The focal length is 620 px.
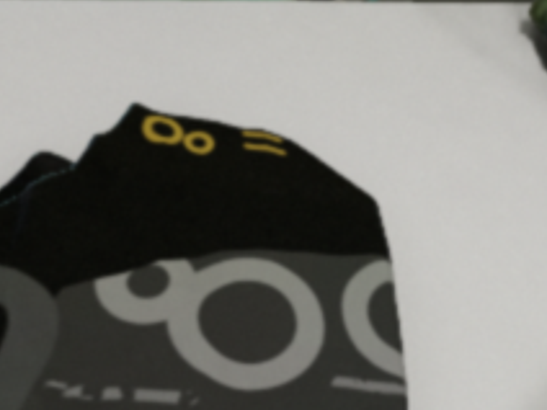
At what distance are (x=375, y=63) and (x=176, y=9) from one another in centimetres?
10.5

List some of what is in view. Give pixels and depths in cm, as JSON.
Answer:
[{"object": "glove", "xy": [150, 372], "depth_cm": 15.6}]

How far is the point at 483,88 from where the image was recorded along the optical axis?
34.6cm

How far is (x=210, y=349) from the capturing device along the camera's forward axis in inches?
6.40

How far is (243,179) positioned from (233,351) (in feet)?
0.211

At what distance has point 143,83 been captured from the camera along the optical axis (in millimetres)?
284

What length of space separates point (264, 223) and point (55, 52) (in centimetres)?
14.3

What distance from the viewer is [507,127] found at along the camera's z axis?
0.323 m

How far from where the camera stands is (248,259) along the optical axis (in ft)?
0.610

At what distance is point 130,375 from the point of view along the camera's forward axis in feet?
0.508

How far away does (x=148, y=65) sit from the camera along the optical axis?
294 millimetres

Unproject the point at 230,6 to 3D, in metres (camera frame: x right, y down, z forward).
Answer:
(-0.020, -0.103, 0.348)

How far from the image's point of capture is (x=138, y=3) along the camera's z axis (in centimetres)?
32.9

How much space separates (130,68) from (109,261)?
0.445ft

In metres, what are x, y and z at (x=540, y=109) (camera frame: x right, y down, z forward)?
(0.151, -0.054, 0.344)
